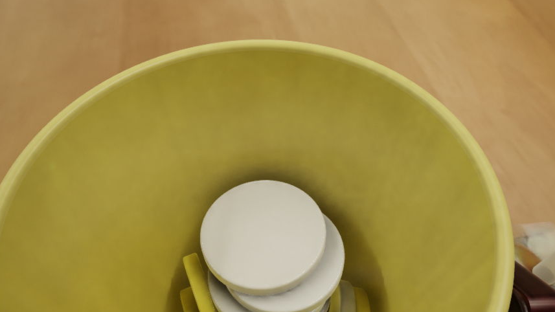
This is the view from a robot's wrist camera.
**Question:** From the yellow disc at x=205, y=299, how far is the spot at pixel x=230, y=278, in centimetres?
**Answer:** 1.1 cm

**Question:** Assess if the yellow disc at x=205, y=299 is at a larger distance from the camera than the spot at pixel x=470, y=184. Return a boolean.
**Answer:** True

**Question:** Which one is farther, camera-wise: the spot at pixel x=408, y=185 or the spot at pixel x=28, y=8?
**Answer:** The spot at pixel x=28, y=8

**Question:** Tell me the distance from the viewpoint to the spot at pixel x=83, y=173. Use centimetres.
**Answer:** 8.5 cm

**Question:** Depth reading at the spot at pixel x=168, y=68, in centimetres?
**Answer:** 9.0 cm

